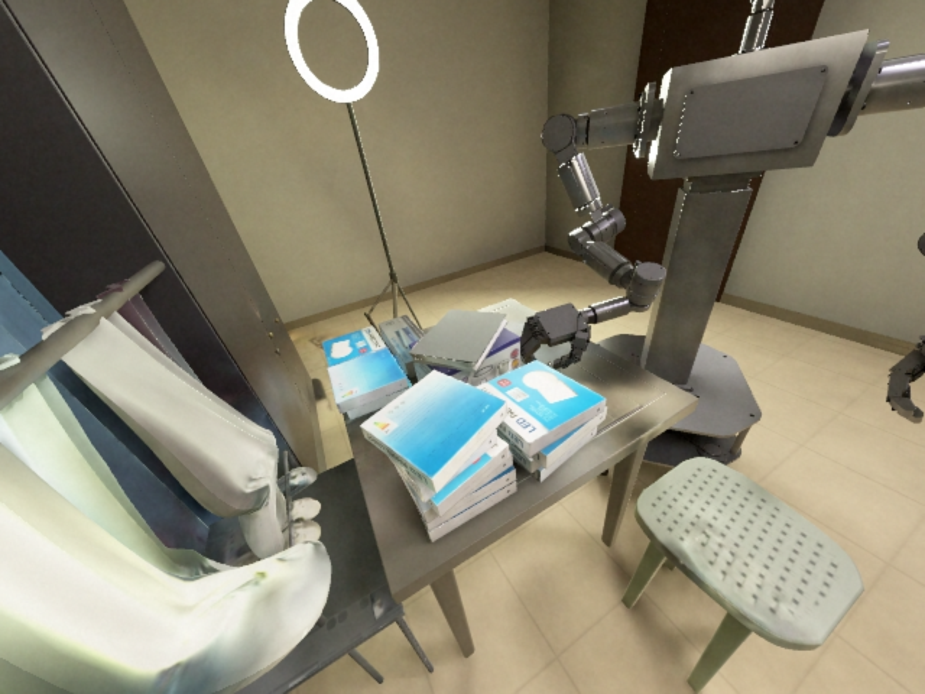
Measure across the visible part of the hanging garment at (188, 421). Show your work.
True size ≈ 47.9 cm
Opposite edges: (95, 328), (286, 519)
Size in pixels = √((286 − 95)² + (519 − 328)²) = 270 px
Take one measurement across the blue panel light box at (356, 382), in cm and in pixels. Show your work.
True size ≈ 17.5 cm
Opposite edges: (332, 391), (399, 367)
Size in pixels = √((399 − 332)² + (391 − 367)²) = 71 px
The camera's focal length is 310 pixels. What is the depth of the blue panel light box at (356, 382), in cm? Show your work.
Depth = focal length × true size ÷ size in pixels = 310 × 17.5 ÷ 71 = 76.4 cm
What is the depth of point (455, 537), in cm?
51.7
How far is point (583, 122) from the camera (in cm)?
84.2
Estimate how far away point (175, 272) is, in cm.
71.4
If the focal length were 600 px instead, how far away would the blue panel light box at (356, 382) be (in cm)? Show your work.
Depth = focal length × true size ÷ size in pixels = 600 × 17.5 ÷ 71 = 147.9 cm
